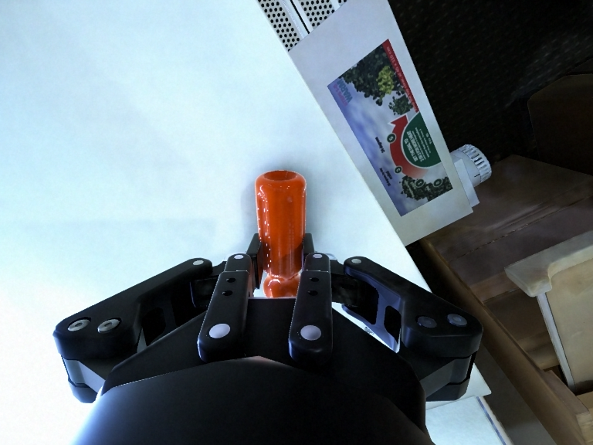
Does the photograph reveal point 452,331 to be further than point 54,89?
No

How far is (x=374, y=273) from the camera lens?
4.12 inches

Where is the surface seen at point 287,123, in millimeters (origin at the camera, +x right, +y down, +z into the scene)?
(-5, -56, 139)

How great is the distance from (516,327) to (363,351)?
0.575 metres

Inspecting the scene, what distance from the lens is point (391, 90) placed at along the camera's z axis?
27.6 centimetres

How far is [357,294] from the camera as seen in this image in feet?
0.377

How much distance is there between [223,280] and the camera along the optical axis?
0.093m

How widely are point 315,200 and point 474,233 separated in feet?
2.285

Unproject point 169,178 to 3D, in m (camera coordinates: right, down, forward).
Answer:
(-0.081, -0.028, 0.155)

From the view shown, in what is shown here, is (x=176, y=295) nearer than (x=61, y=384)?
Yes

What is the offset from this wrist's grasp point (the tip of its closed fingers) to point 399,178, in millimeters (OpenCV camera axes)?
(145, -75, 154)

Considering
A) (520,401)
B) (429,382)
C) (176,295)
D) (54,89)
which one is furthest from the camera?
(520,401)

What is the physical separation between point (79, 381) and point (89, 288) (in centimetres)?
16.2

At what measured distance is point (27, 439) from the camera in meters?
0.239

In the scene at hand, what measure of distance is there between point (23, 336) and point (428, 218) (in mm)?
477

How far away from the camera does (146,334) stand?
3.90 inches

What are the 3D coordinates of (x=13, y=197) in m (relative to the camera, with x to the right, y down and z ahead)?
(-0.189, -0.017, 0.163)

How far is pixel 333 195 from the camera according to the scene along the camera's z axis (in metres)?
0.159

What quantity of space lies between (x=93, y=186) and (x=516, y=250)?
2.506ft

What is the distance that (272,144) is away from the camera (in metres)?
0.145

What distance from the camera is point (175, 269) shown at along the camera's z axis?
4.34 inches

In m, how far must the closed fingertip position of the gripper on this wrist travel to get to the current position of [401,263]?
0.090

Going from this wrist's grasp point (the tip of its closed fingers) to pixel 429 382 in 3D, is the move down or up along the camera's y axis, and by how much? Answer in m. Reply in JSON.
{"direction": "down", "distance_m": 0.029}

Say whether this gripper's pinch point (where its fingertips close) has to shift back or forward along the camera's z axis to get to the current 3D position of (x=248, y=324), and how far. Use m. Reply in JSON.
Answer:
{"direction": "back", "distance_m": 0.090}

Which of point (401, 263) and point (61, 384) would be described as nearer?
point (401, 263)

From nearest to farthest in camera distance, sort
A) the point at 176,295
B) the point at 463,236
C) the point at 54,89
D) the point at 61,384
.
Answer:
1. the point at 176,295
2. the point at 54,89
3. the point at 61,384
4. the point at 463,236

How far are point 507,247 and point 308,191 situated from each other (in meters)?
0.658
